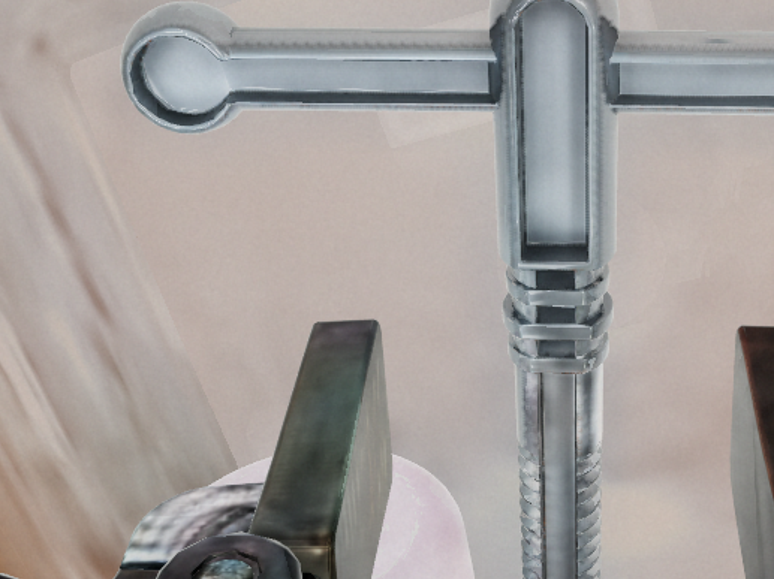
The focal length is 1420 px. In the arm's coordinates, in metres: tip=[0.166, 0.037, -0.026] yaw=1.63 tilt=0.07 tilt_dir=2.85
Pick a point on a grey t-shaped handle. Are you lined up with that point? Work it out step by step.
Grey t-shaped handle: at (554, 78)
Where the gripper would land: (548, 221)
Offset right in the image ~ 0.001 m
Offset up in the image ~ 0.022 m
Image right, in the arm's axes = (cos(yaw), sin(yaw)) = (cos(1.63), sin(1.63)) = (-0.059, 0.998)
Image up, in the arm's axes = (-sin(yaw), cos(yaw)) = (-0.998, -0.059)
Move = offset right * image right + offset up * image up = 0.001 * (-0.059, 0.998) + 0.022 * (-0.998, -0.059) = (-0.022, 0.000) m
New position = tip + move = (0.166, 0.037) + (-0.022, 0.000) = (0.144, 0.037) m
Length of the move = sqrt((-0.022)**2 + 0.000**2) = 0.022 m
Lined up (within 0.02 m)? 0.022 >= 0.02, so no
